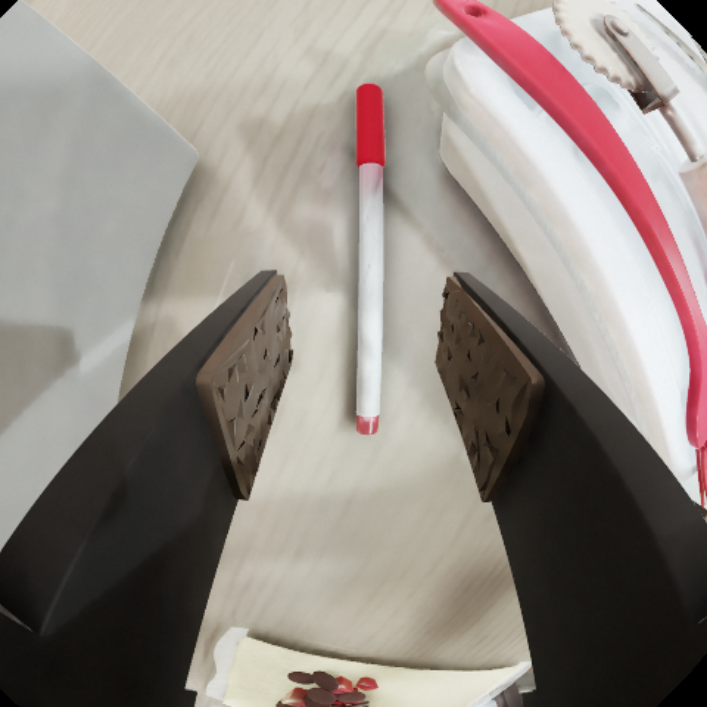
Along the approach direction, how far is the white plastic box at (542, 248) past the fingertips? 2.4 centimeters
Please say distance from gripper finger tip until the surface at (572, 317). 8.4 centimeters
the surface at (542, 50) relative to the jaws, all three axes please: right by 4.9 centimeters / up by 8.1 centimeters / forward by 1.3 centimeters
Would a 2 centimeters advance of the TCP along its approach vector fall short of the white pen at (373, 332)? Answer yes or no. yes
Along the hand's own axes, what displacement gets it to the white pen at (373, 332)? right by 0.4 centimeters / down by 1.9 centimeters / forward by 3.4 centimeters
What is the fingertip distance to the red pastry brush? 8.2 centimeters
